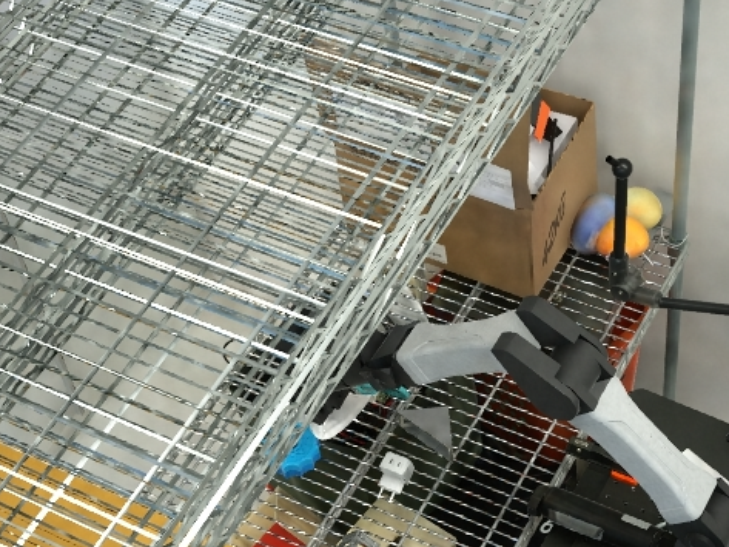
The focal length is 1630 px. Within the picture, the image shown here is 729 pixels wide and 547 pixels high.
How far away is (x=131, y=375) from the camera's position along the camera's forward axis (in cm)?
339.0

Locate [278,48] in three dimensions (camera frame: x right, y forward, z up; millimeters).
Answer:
(-92, 1728, 239)

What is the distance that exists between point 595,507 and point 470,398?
52.6cm

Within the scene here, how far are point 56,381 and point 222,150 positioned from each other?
5.507ft

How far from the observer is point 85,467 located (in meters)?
3.247

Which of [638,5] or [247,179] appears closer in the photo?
[247,179]

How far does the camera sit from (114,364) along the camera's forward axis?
3359 mm

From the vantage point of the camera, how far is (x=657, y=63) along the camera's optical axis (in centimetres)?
243.2

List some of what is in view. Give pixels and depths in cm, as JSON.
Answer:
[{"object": "black cylinder", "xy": [648, 543], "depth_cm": 211.0}, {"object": "white power adapter", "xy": [398, 464], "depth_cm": 229.1}]

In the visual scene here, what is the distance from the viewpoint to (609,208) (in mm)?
2540

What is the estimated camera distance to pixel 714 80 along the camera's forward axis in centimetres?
240.0

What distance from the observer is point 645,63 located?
96.25 inches

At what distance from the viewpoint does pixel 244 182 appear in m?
1.518

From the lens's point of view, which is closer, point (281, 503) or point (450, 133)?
point (450, 133)

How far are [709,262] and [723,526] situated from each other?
0.835 metres

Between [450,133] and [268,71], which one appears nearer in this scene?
[450,133]

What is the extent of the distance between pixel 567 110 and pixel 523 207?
246 millimetres

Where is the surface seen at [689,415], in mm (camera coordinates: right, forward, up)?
(460, 2295, -200)
